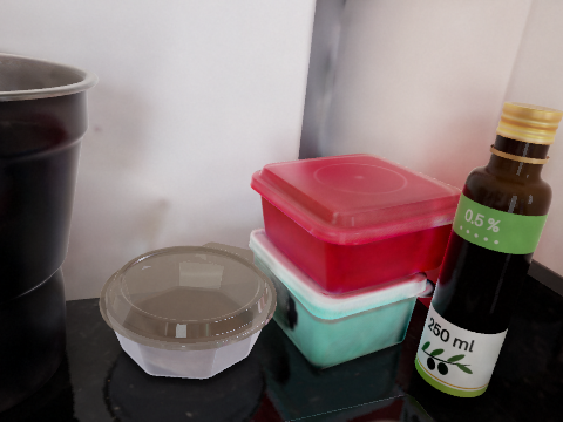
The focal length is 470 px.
Does the dark olive oil bottle seen at [516, 218] fall at a range of less than 40 cm from the camera?
A: Yes
B: No
A

Point [333, 202] closer than 50 cm to the lens?
A: Yes
B: No
A

Work out how far point [340, 208] is from the dark olive oil bottle seen at [516, 218].
A: 10.7 cm
B: 5.1 cm
A

Could you tell me how far apart point [59, 218] and point [128, 396] really are?
A: 20.9 cm
B: 12.6 cm
B

closest to cam between point [12, 80] and point [372, 155]?
A: point [12, 80]
B: point [372, 155]
A

What is the true 3D distance from point [12, 80] to point [305, 416]?
A: 30.3 cm
B: 57.2 cm
A

Find the depth of point [128, 396].
A: 31.0 cm
B: 22.0 cm
C: 15.6 cm
D: 11.1 cm
A

